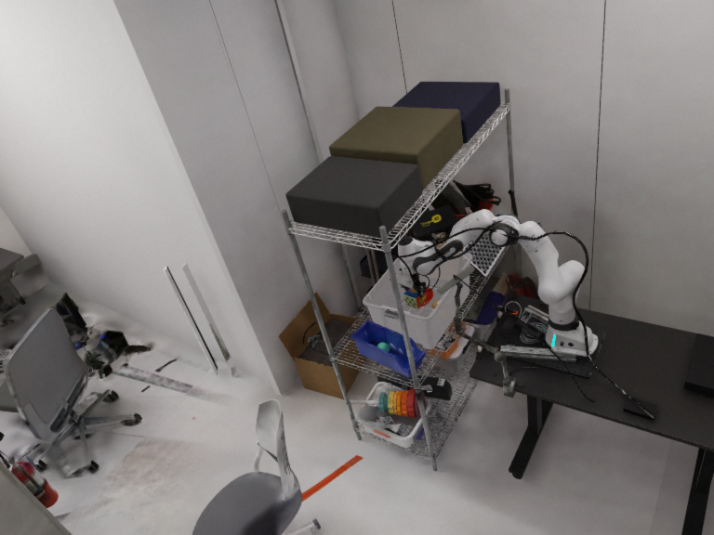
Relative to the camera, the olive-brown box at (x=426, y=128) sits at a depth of two hundred fifty-nine centimetres.
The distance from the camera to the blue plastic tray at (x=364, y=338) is two hundred ninety-eight centimetres.
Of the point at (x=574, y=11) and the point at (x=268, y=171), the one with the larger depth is the point at (x=268, y=171).
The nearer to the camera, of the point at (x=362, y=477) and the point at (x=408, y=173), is the point at (x=408, y=173).
